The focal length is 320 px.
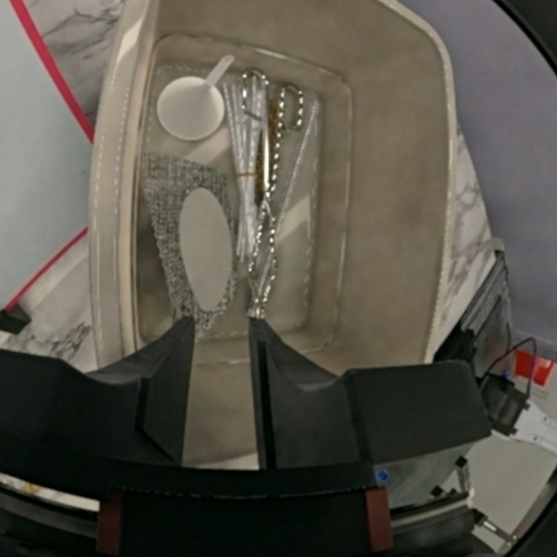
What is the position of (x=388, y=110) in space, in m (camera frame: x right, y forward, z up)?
(0.090, 0.221, 0.136)

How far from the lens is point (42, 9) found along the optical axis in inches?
5.80

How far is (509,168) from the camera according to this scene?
420 millimetres

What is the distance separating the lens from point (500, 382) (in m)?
0.35

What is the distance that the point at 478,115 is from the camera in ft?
1.32

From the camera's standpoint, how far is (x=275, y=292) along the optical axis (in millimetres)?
303

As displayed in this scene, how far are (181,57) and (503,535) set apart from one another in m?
1.44

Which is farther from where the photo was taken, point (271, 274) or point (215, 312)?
point (271, 274)

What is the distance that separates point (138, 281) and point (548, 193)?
60.6 cm

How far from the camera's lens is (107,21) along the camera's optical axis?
0.594 ft

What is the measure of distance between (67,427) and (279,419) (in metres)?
0.06

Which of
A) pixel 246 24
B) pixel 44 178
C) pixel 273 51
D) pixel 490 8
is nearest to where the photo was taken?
pixel 44 178

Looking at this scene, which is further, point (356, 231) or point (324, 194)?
point (324, 194)

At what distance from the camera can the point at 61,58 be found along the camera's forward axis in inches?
6.80

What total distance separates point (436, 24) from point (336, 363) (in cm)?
50.3

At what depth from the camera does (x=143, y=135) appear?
218 mm

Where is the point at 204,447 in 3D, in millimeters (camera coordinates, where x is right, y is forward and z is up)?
(-39, 150, -91)

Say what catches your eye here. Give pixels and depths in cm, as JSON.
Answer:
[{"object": "silver metal utensil", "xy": [270, 205], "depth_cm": 26.1}, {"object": "white utensil", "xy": [200, 100], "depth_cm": 19.7}, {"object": "grey wire gauze", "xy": [209, 213], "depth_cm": 20.6}]
